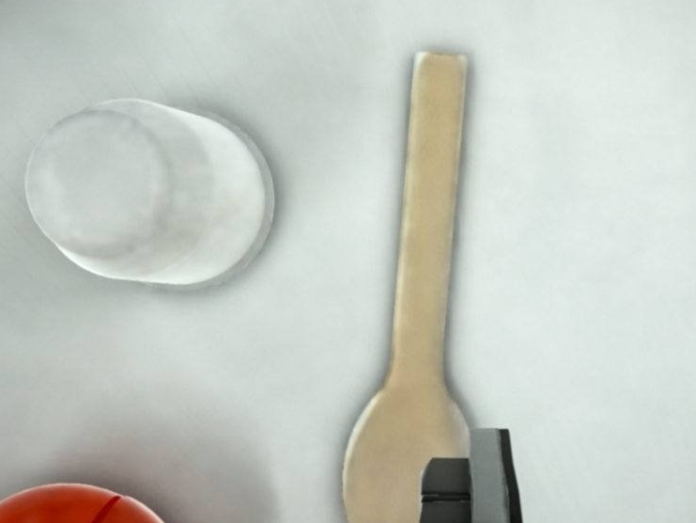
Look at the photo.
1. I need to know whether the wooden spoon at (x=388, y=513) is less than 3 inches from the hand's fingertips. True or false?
false
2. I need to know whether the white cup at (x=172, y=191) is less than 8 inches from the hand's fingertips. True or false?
true
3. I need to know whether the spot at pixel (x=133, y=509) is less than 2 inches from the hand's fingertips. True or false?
false
